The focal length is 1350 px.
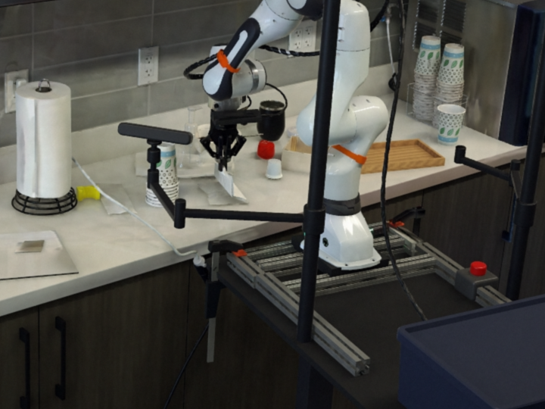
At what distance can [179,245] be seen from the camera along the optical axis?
11.339ft

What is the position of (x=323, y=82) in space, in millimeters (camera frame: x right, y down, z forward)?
(108, -258, 2862)

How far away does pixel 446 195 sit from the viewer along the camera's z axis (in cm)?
413.5

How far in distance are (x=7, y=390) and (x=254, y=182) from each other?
99.7cm

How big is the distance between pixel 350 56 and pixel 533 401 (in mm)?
1023

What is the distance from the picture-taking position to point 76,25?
147.08 inches

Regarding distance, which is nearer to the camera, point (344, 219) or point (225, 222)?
point (344, 219)

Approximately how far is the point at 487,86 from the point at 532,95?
16.2 centimetres

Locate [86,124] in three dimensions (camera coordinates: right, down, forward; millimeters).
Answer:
(-534, -229, 3880)

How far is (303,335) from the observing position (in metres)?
3.10

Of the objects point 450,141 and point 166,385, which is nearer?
point 166,385

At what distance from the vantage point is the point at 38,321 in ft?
10.64

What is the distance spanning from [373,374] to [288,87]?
1.56 metres

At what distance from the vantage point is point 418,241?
3564mm

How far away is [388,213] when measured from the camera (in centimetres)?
397.9

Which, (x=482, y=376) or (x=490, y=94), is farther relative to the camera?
(x=490, y=94)

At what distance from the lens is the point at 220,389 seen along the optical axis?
3757mm

